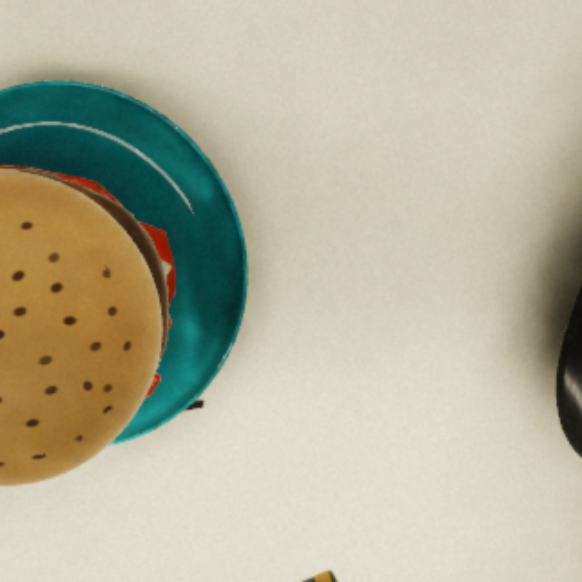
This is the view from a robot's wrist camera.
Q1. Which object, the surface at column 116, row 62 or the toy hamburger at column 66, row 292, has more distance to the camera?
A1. Between the surface at column 116, row 62 and the toy hamburger at column 66, row 292, the one lying at greater depth is the surface at column 116, row 62.

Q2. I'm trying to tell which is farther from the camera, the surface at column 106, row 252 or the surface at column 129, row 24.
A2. Checking the surface at column 106, row 252 against the surface at column 129, row 24, the farther from the camera turns out to be the surface at column 129, row 24.

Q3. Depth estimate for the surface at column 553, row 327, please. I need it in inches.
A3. From where the picture was taken, the surface at column 553, row 327 is about 8.3 inches away.

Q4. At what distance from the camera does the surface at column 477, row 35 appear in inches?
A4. The camera sees the surface at column 477, row 35 at a depth of 7.4 inches.

